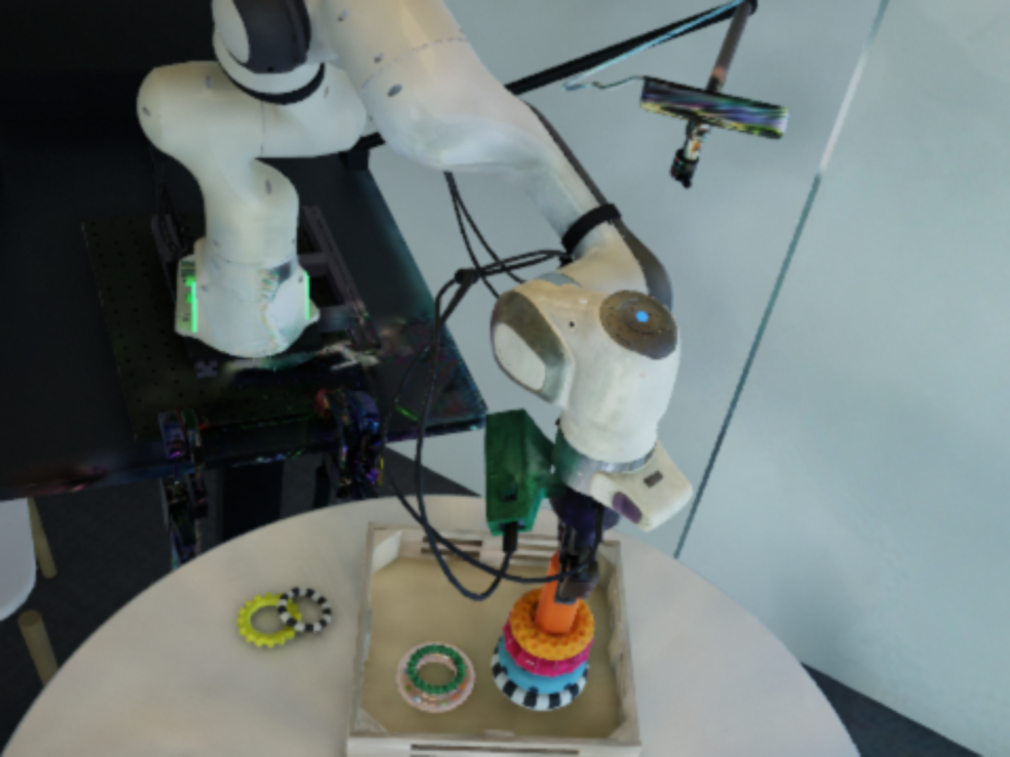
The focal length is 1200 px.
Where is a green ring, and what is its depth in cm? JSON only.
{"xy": [426, 688], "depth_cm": 127.9}
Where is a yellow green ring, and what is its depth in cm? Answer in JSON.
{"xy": [253, 633], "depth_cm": 130.3}
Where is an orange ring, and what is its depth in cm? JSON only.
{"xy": [571, 642], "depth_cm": 124.4}
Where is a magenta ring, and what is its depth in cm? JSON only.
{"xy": [558, 665], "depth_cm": 125.1}
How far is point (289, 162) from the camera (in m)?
2.018
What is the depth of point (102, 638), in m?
1.269
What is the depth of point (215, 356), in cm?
158.1
